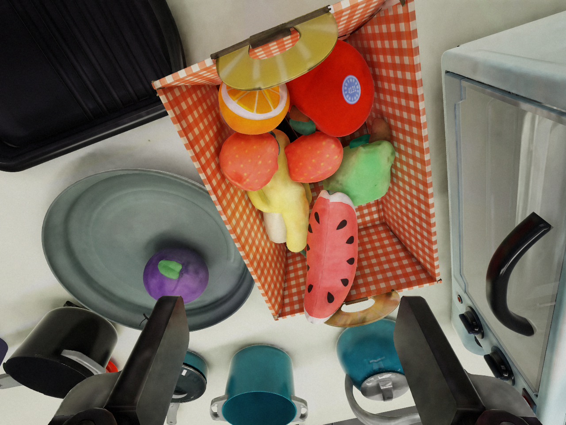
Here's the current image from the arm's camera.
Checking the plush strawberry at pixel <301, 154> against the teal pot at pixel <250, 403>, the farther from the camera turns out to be the teal pot.
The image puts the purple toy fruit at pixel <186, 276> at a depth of 0.37 metres.
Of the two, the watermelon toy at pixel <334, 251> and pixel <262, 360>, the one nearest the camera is the watermelon toy at pixel <334, 251>.
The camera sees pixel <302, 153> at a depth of 0.29 metres.
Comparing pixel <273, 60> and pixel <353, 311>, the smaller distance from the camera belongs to pixel <273, 60>.
